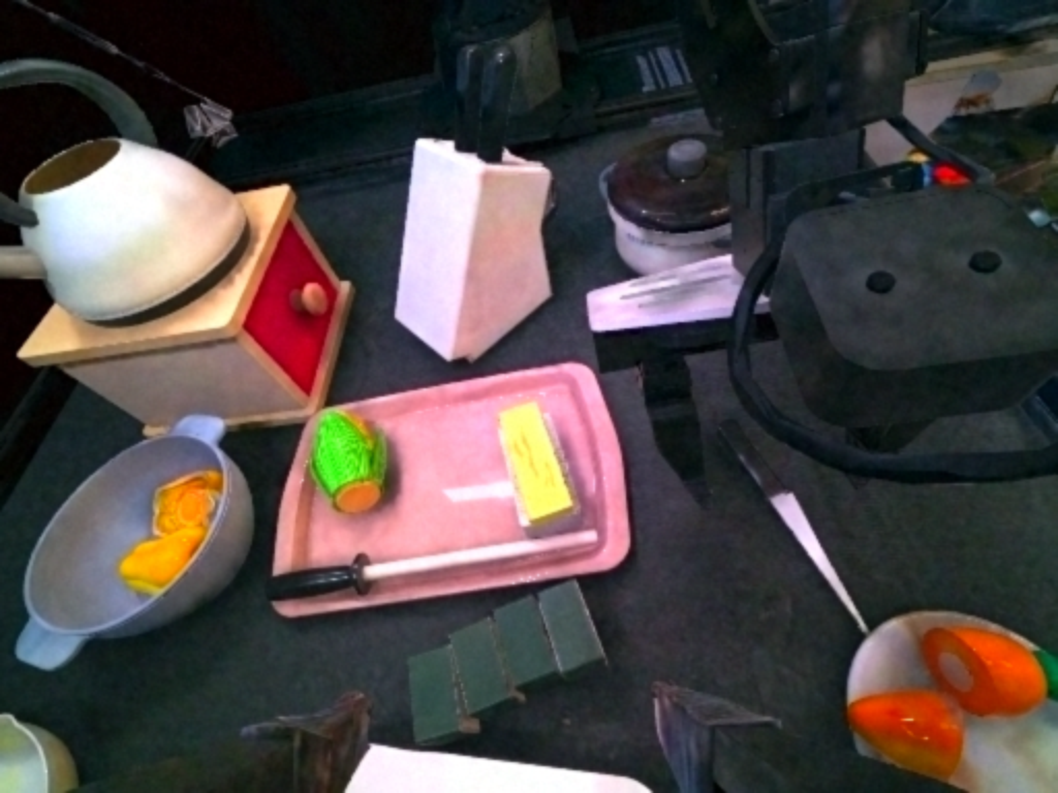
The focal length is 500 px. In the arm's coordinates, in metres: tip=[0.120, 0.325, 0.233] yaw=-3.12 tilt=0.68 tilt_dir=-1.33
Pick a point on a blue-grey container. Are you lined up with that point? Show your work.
Blue-grey container: at (69, 583)
Spot straight below the gripper: (578, 727)
Gap right in the picture ≈ -0.303 m
Gap up in the picture ≈ 0.075 m
Picture right, in the arm's axes = (cos(yaw), sin(yaw)) = (cos(-3.12), sin(-3.12)) = (-1.000, -0.022)
Picture up, in the arm's axes = (-sin(yaw), cos(yaw)) = (0.022, -1.000)
Move = gap right × picture right + gap up × picture up = -0.303 × (-1.000, -0.022) + 0.075 × (0.022, -1.000) = (0.305, -0.068) m
Target = tip + move = (0.120, 0.325) + (0.305, -0.068) = (0.425, 0.257) m
Length of the move = √(0.305² + (-0.068)²) = 0.312 m
Lined up (within 0.02 m)? 0.312 ≥ 0.02, so no
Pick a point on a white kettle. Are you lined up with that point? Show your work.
White kettle: at (166, 219)
Spot straight below the gripper: (578, 727)
Gap right in the picture ≈ -0.209 m
Gap up in the picture ≈ 0.243 m
Picture right, in the arm's axes = (cos(yaw), sin(yaw)) = (cos(-3.12), sin(-3.12)) = (-1.000, -0.022)
Picture up, in the arm's axes = (-sin(yaw), cos(yaw)) = (0.022, -1.000)
Move = gap right × picture right + gap up × picture up = -0.209 × (-1.000, -0.022) + 0.243 × (0.022, -1.000) = (0.214, -0.238) m
Target = tip + move = (0.120, 0.325) + (0.214, -0.238) = (0.334, 0.087) m
Length of the move = √(0.214² + (-0.238)²) = 0.320 m
Lined up (within 0.02 m)? 0.320 ≥ 0.02, so no
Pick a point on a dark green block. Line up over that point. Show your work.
Dark green block: at (513, 626)
Spot straight below the gripper: (578, 727)
Gap right in the picture ≈ -0.025 m
Gap up in the picture ≈ 0.040 m
Picture right, in the arm's axes = (cos(yaw), sin(yaw)) = (cos(-3.12), sin(-3.12)) = (-1.000, -0.022)
Picture up, in the arm's axes = (-sin(yaw), cos(yaw)) = (0.022, -1.000)
Move = gap right × picture right + gap up × picture up = -0.025 × (-1.000, -0.022) + 0.040 × (0.022, -1.000) = (0.026, -0.039) m
Target = tip + move = (0.120, 0.325) + (0.026, -0.039) = (0.146, 0.286) m
Length of the move = √(0.026² + (-0.039)²) = 0.047 m
Lined up before the move (within 0.02 m)? 0.047 ≥ 0.02, so no
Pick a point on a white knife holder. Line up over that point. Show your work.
White knife holder: at (463, 207)
Spot straight below the gripper: (578, 727)
Gap right in the picture ≈ -0.045 m
Gap up in the picture ≈ 0.270 m
Picture right, in the arm's axes = (cos(yaw), sin(yaw)) = (cos(-3.12), sin(-3.12)) = (-1.000, -0.022)
Picture up, in the arm's axes = (-sin(yaw), cos(yaw)) = (0.022, -1.000)
Move = gap right × picture right + gap up × picture up = -0.045 × (-1.000, -0.022) + 0.270 × (0.022, -1.000) = (0.051, -0.269) m
Target = tip + move = (0.120, 0.325) + (0.051, -0.269) = (0.171, 0.056) m
Length of the move = √(0.051² + (-0.269)²) = 0.274 m
Lined up before the move (within 0.02 m)? 0.274 ≥ 0.02, so no
